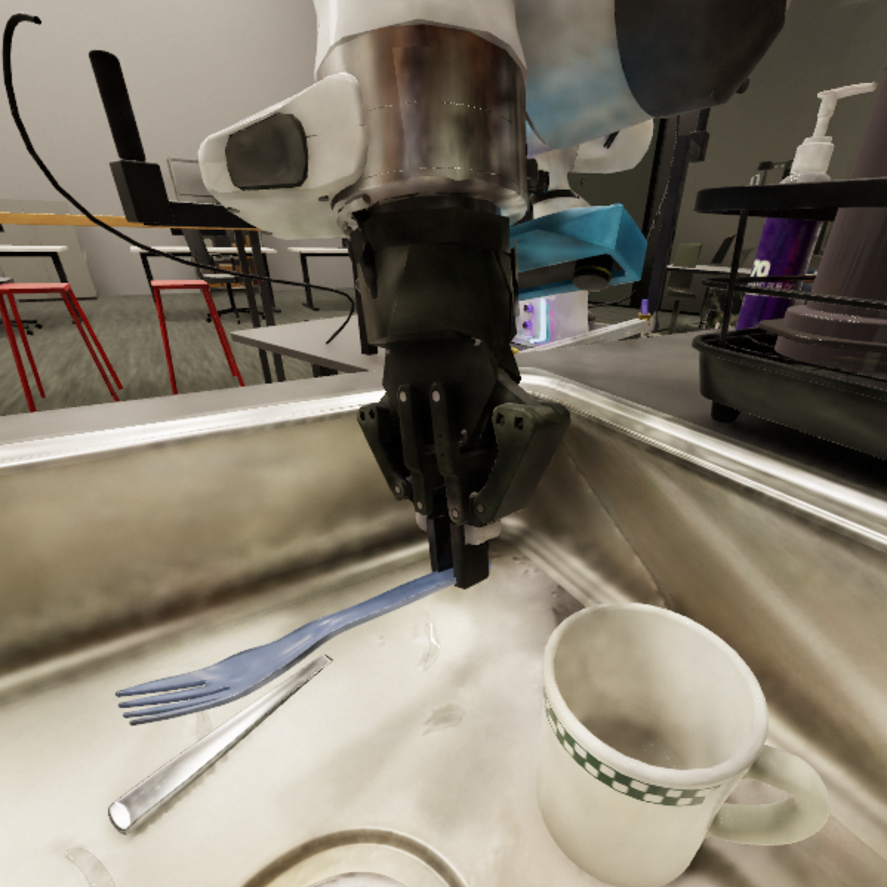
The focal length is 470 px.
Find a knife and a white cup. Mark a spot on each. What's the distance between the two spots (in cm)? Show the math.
Knife: pixel (228, 732), depth ≈ 23.9 cm
White cup: pixel (607, 732), depth ≈ 24.0 cm
Difference in the image plane ≈ 19.4 cm
Depth difference = 24.0 − 23.9 = 0.1 cm
Straight-line distance = √(difference in the image plane² + depth difference²) = √(19.4² + 0.1²) = 19.4 cm
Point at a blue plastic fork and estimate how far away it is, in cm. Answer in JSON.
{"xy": [243, 673], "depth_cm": 18.5}
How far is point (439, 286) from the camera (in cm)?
18.8
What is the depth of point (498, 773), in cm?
23.0
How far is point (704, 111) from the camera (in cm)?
107.3
